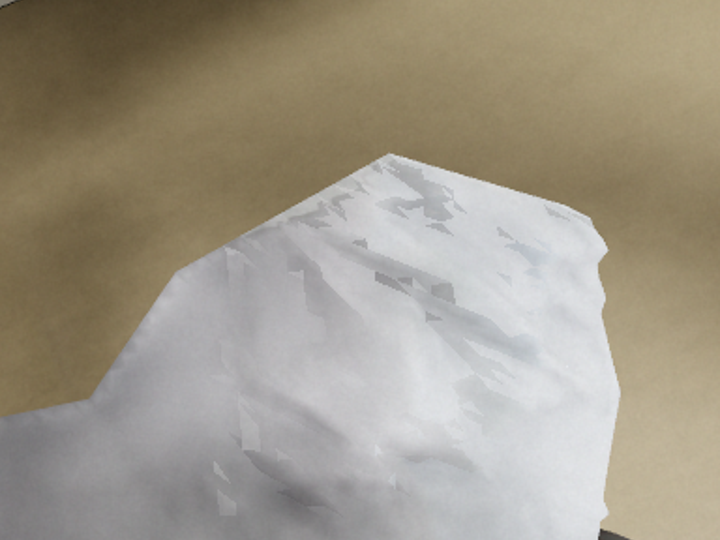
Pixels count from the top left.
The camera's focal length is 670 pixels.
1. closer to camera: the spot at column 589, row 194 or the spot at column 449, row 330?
the spot at column 449, row 330
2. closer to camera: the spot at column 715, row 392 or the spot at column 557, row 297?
the spot at column 557, row 297
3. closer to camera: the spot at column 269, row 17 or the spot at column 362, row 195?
the spot at column 362, row 195
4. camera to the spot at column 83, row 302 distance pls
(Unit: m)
0.327 m
